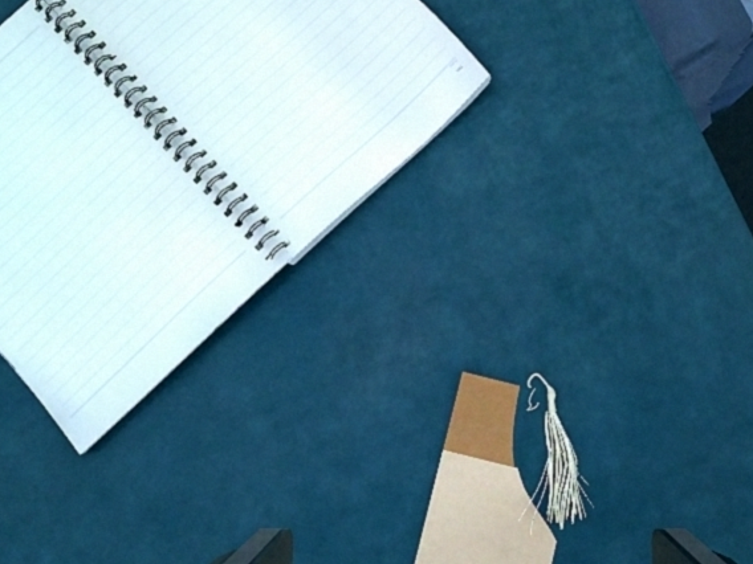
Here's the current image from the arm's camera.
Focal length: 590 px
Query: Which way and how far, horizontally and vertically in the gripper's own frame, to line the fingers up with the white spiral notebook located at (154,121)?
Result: left: 16.9 cm, up: 17.3 cm
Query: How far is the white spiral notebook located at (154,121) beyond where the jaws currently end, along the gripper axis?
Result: 16.2 cm
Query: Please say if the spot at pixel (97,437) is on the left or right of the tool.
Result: left
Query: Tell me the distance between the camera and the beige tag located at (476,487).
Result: 31.0 cm
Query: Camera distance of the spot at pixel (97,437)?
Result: 30.8 cm
